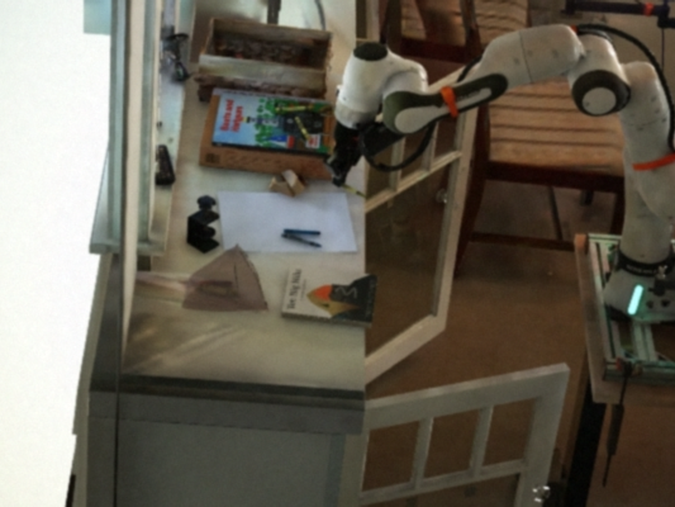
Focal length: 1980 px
what depth is the book at pixel (310,297) at
Report lengths in m. 3.98 m
The brown wooden crate at pixel (256,71) from the book at pixel (310,297), distance in m? 0.73 m
How much is the distance from the spot at pixel (371,143) to the dark goblet at pixel (172,55) in m? 0.60 m
